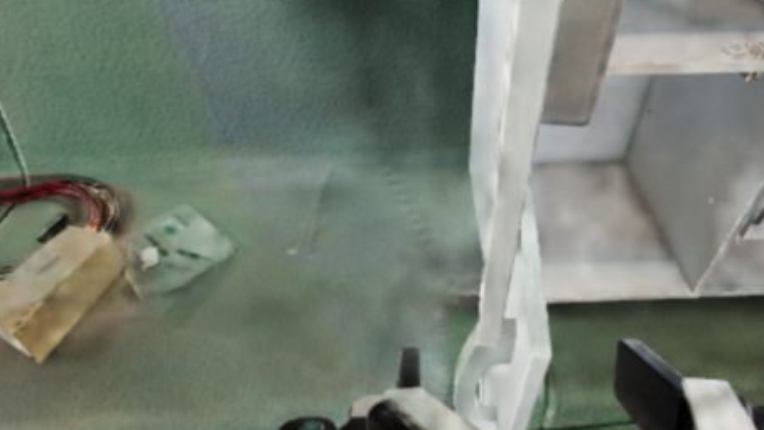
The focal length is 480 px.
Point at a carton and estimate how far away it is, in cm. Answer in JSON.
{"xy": [76, 280], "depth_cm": 58.1}
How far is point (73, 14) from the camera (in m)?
0.701
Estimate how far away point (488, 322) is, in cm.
18.7
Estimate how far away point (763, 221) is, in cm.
48.3
